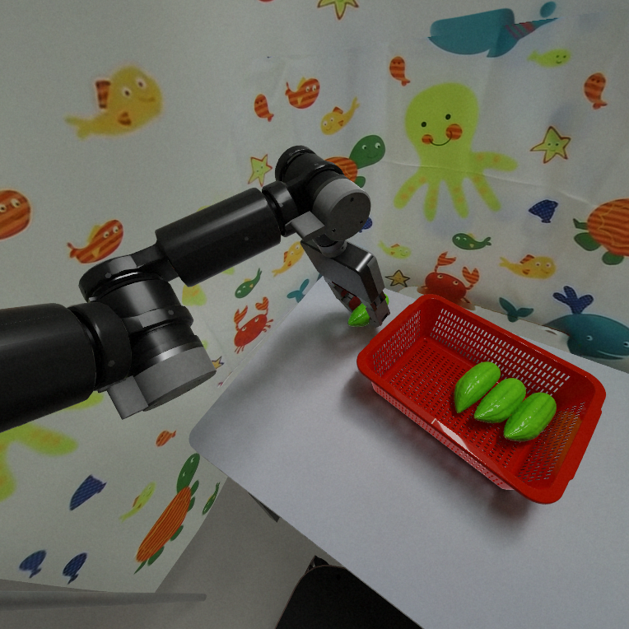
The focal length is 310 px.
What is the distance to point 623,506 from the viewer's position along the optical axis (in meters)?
0.489

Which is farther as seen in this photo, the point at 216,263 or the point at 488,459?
the point at 488,459

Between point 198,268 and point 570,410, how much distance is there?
2.070 ft

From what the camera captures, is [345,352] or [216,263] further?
[345,352]

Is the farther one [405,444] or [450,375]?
[450,375]

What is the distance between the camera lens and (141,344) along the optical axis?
271 mm

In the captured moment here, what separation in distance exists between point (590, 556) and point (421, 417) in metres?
0.302

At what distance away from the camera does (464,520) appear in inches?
19.23

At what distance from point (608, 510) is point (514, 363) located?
0.253m

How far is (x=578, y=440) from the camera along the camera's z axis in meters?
0.458

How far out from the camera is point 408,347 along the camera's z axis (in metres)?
0.697

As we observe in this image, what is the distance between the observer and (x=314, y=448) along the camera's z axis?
576 mm

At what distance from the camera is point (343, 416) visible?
0.615 m

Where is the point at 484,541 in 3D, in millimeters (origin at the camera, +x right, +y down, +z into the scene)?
(259, 344, 470)

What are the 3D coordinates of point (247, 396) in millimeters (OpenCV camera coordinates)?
(-142, 173, 656)

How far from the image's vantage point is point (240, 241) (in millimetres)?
312

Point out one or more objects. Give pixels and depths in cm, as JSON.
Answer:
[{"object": "green bitter melon", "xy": [482, 372], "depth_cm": 60.1}, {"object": "red plastic basket", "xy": [450, 370], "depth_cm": 66.3}]

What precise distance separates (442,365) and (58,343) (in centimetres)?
65.6
